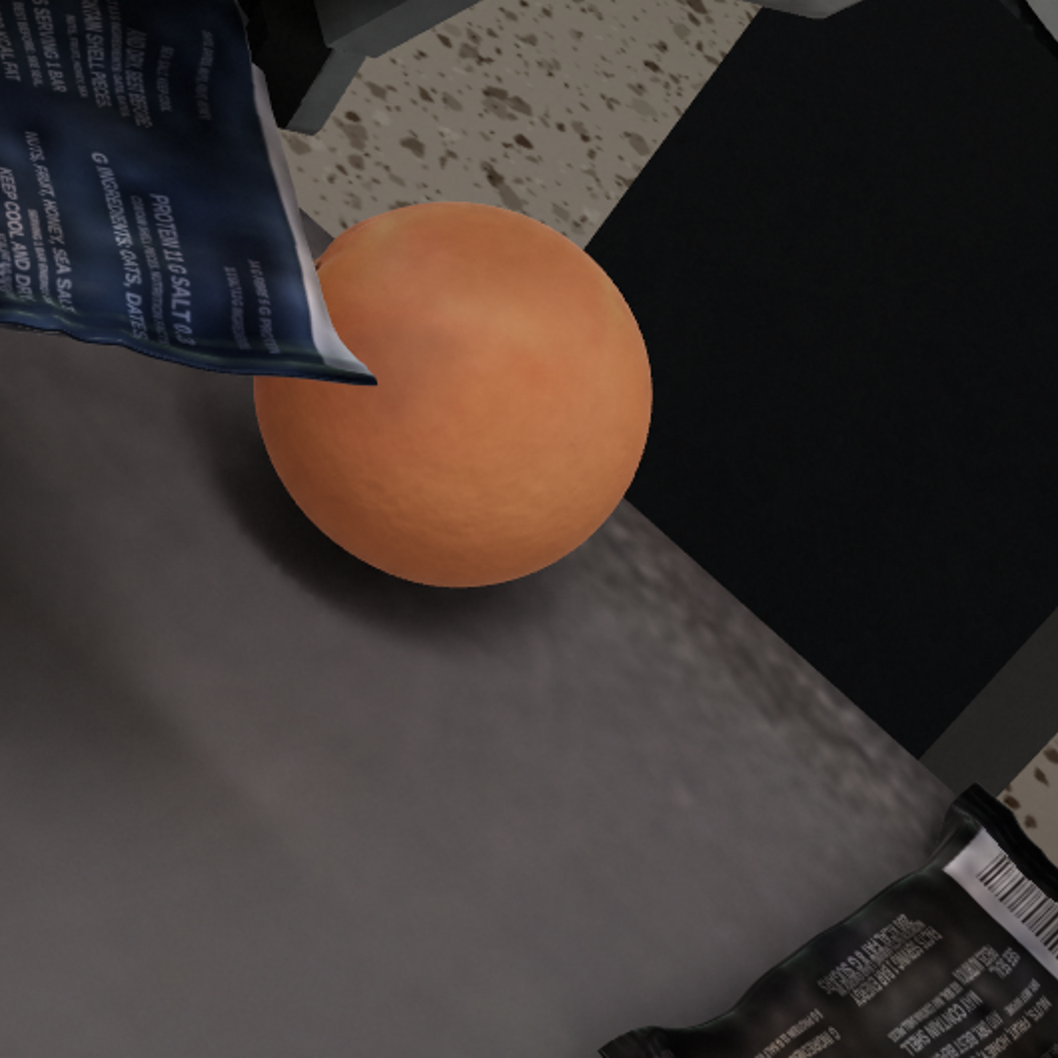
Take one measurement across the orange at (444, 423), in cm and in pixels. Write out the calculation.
Actual span ≈ 5.6 cm
Endpoints: (371, 564), (548, 227)
Apparent span = √((548 − 371)² + (564 − 227)²) = 381 px
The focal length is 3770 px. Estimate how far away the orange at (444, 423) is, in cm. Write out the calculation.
Depth = focal length × actual span ÷ apparent span = 3770 × 5.6 ÷ 381 = 55.4 cm
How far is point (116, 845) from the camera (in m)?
0.507
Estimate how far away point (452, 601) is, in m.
0.578
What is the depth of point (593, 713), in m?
0.577
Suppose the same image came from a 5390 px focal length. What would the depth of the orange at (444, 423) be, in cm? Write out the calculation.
Depth = focal length × actual span ÷ apparent span = 5390 × 5.6 ÷ 381 = 79.2 cm
